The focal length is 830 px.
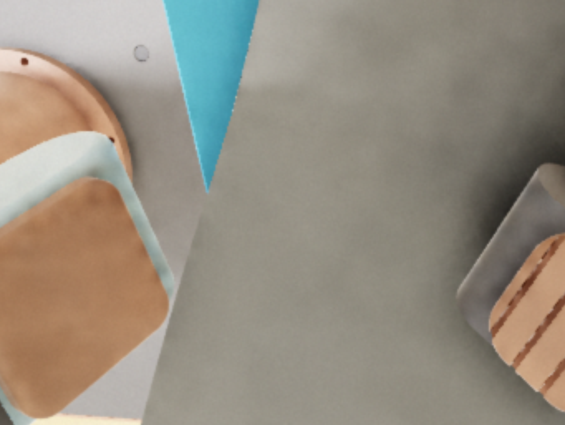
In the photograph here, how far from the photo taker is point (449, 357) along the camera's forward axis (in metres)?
0.114

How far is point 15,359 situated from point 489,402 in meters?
0.064

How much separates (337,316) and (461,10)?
46mm

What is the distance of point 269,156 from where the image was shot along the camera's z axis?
116 mm

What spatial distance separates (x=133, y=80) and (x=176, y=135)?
5.3cm

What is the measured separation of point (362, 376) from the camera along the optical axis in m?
0.120

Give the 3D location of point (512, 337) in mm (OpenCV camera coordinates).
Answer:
(25, 14, 91)

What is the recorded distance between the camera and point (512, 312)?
90 millimetres

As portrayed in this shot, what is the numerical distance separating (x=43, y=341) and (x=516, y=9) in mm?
65

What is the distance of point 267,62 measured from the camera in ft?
0.369

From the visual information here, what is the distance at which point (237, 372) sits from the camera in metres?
0.129

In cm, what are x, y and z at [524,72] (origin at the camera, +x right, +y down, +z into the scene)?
(3.0, -1.7, 9.9)

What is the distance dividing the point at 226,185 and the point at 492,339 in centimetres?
4.6

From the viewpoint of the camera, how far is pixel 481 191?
10.5 centimetres

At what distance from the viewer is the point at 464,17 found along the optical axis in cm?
10.0

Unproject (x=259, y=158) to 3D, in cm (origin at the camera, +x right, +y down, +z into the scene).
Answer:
(-0.3, -0.8, 11.7)

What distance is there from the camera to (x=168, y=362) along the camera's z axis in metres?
0.133

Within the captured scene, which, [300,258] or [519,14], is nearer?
[519,14]
